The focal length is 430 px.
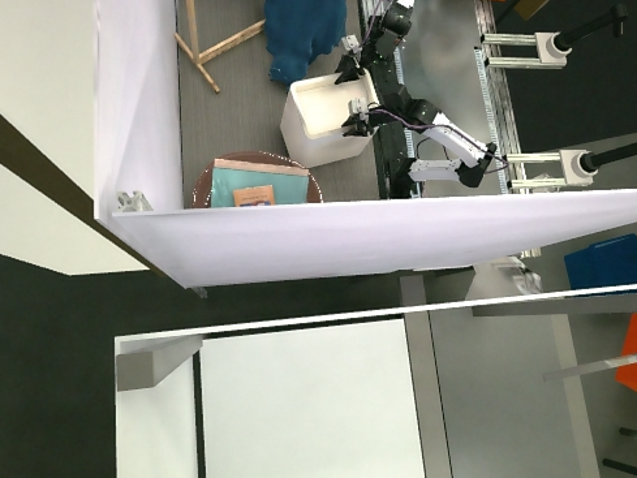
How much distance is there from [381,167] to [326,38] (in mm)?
500

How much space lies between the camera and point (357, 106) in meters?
1.196

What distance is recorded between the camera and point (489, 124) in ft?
5.864

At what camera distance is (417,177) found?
4.831 feet

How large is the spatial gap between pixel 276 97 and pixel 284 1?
1.049 feet

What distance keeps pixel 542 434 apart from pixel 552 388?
16.7 cm

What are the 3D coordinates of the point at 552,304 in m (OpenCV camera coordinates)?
(0.651, 0.181, 1.210)

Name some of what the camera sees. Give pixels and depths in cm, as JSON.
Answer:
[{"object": "folder", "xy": [288, 169], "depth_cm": 142.5}, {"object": "wooden clothes rack", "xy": [192, 20], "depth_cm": 132.3}, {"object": "teal board", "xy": [287, 193], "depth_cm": 143.2}, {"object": "white box", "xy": [318, 142], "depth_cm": 136.4}]

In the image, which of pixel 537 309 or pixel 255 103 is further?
pixel 255 103

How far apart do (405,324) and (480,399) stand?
0.372 meters

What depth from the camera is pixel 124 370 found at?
48.4 cm

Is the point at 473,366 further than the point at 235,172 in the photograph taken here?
Yes

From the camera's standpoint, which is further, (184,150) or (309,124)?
(184,150)

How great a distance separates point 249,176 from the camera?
1.393 metres

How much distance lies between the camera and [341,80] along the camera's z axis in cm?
138.2

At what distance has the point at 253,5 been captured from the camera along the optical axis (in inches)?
65.91

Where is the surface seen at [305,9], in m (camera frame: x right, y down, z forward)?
(-0.045, -0.784, 1.472)

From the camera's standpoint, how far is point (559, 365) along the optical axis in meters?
1.638
